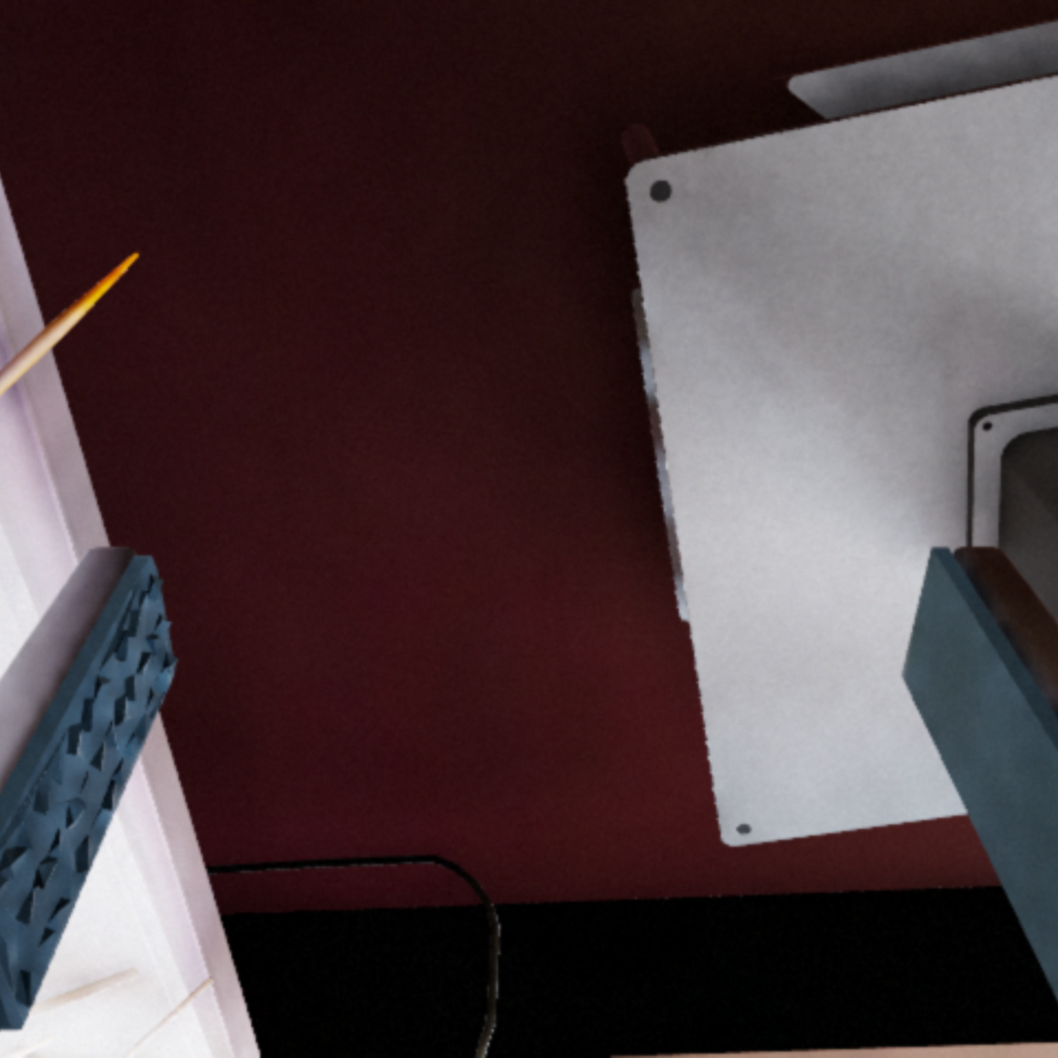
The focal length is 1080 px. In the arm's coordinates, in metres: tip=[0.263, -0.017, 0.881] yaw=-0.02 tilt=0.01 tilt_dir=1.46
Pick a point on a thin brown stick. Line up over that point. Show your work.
Thin brown stick: at (42, 344)
Going straight down, the gripper lands at: (519, 2)
Offset right in the image: about -0.091 m
Offset up in the image: about 0.006 m, ignoring height (the point only appears below the landing spot because of the viewpoint)
Image right, in the arm's axes = (cos(yaw), sin(yaw)) = (cos(-0.02), sin(-0.02)) = (1.000, -0.020)
Image up, in the arm's axes = (-sin(yaw), cos(yaw)) = (0.020, 1.000)
Move = offset right * image right + offset up * image up = -0.091 * (1.000, -0.020) + 0.006 * (0.020, 1.000) = (-0.091, 0.008) m
Target = tip + move = (0.263, -0.017) + (-0.091, 0.008) = (0.172, -0.009) m
Distance to move = sqrt((-0.091)^2 + 0.008^2) = 0.091 m
Lined up already (within 0.02 m)? 0.091 >= 0.02, so no
